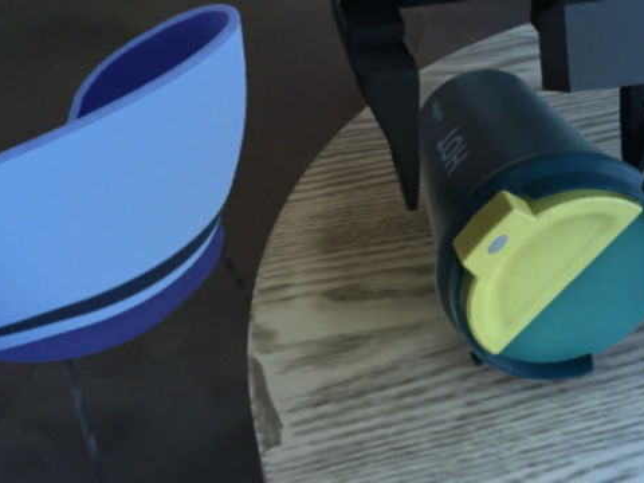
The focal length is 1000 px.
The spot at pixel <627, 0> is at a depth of 9.9 inches.
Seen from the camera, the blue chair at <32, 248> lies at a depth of 47.0 inches.
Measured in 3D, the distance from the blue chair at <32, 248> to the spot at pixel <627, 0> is 40.7 inches.
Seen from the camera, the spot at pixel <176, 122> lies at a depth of 46.6 inches.
